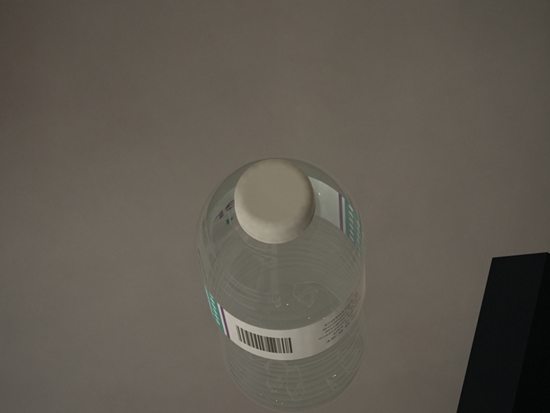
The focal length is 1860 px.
Operator: Looking at this photo, what's the depth of the water bottle seen at (318, 326)? I need it in cm.
Robot: 70.0
Operator: What is the distance between the water bottle seen at (318, 326) and the point at (230, 337), measured point to point? I need it in cm.
Robot: 4.9
Operator: What is the true 3D distance from the point at (290, 352) to the point at (476, 342)? I need it in cm.
Robot: 10.8
Operator: Depth reading at the point at (230, 337)? I need it in cm.
Robot: 73.4
Operator: Depth estimate for the point at (337, 325), please. I need it in cm.
Robot: 71.5
Operator: From where this photo was taken, how far away is the point at (290, 352)? I need it in cm.
Robot: 72.1
